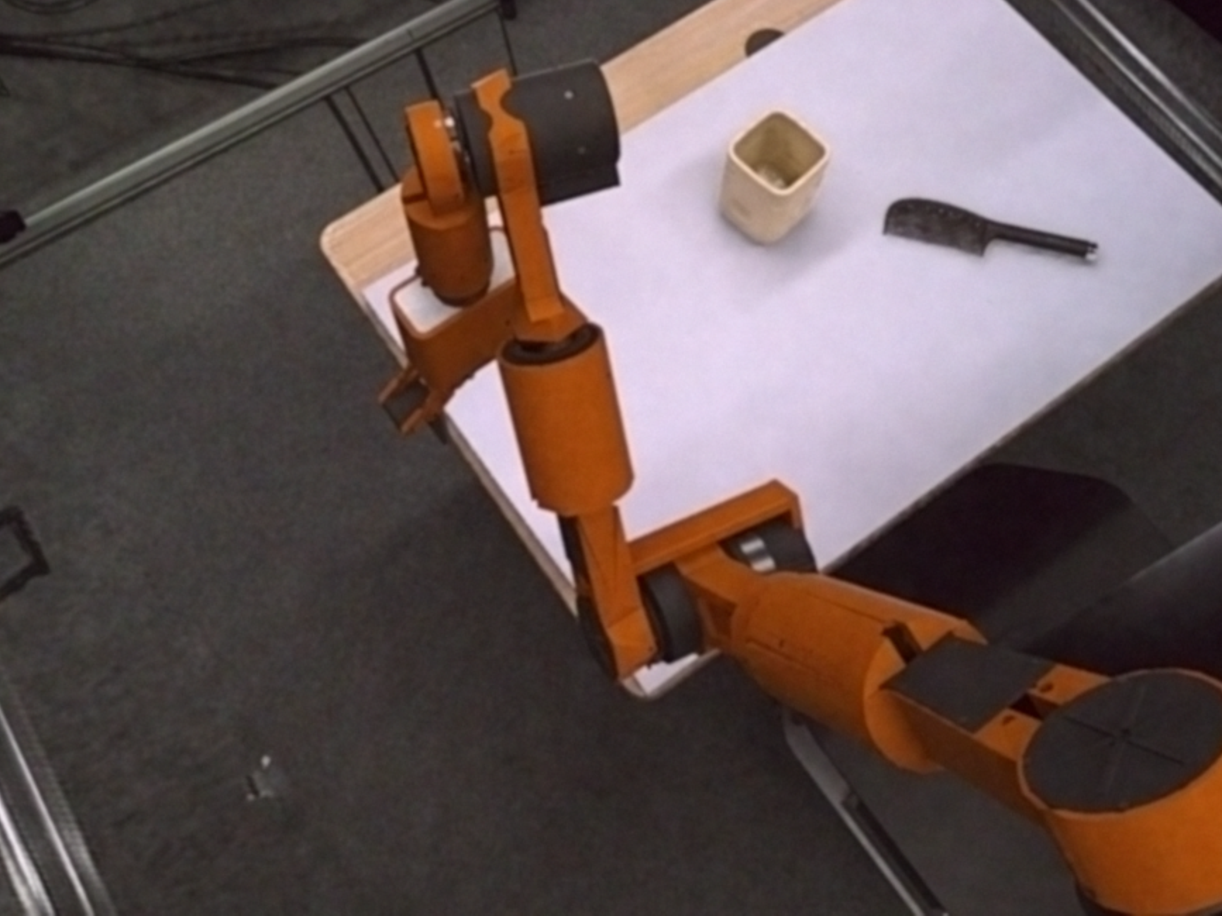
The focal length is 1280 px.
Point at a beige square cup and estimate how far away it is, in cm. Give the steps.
Location: (761, 174)
Edges: (732, 221), (809, 128)
Apparent size = √((809 - 732)² + (221 - 128)²) = 121 px
Actual size ≈ 12.5 cm
Distance = focal length × actual size / apparent size = 1280 × 12.5 / 121 = 132.2 cm
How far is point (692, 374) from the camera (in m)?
1.293
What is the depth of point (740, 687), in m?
1.793
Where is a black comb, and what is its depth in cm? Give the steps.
Location: (1091, 247)
Edges: (886, 212), (1092, 259)
Apparent size = √((1092 - 886)² + (259 - 212)²) = 211 px
Actual size ≈ 21.3 cm
Distance = focal length × actual size / apparent size = 1280 × 21.3 / 211 = 129.2 cm
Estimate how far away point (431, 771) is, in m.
1.753
